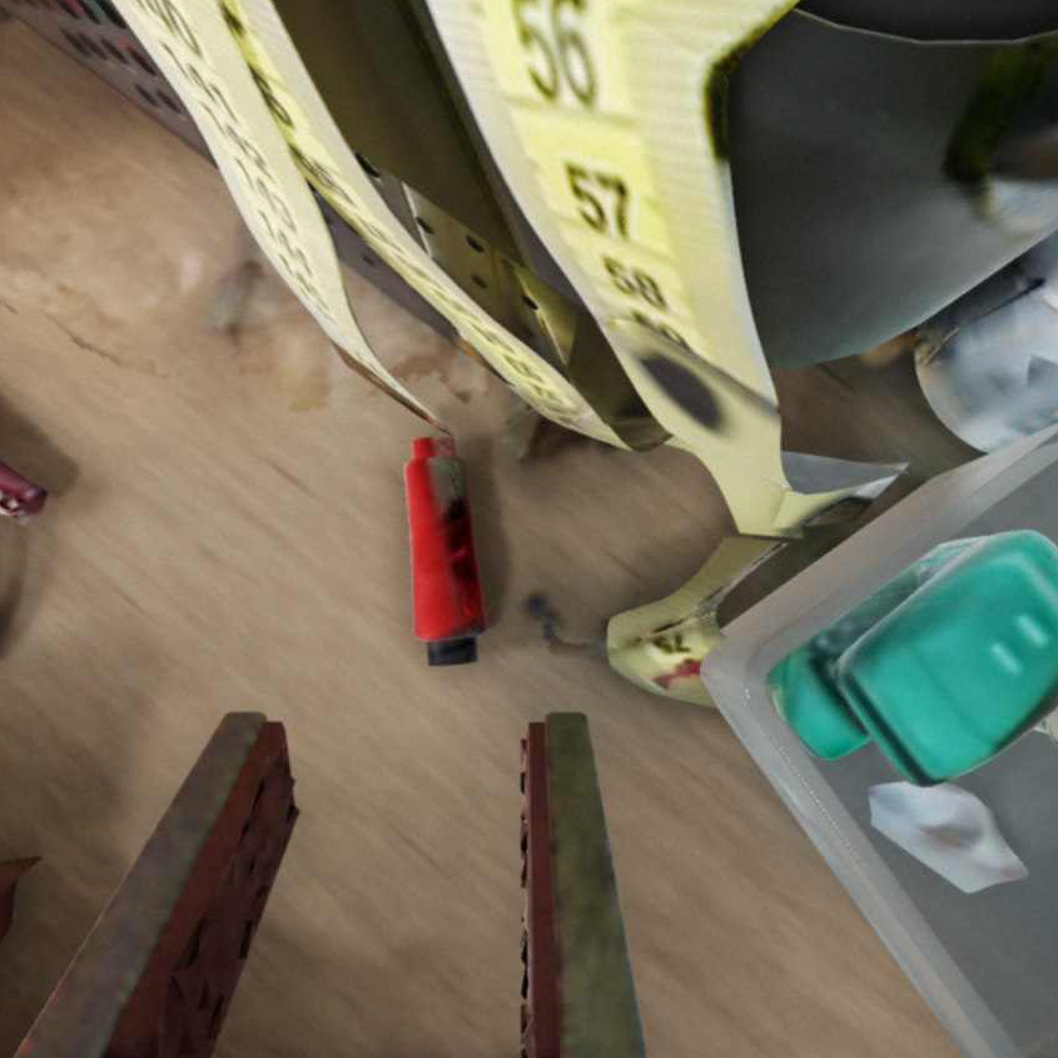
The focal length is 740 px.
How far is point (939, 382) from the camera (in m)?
0.173
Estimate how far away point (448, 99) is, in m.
0.064
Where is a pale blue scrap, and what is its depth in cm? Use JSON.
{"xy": [942, 825], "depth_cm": 16.7}
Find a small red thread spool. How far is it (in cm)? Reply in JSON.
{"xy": [438, 530], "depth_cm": 16.4}
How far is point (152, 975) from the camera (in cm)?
6.3
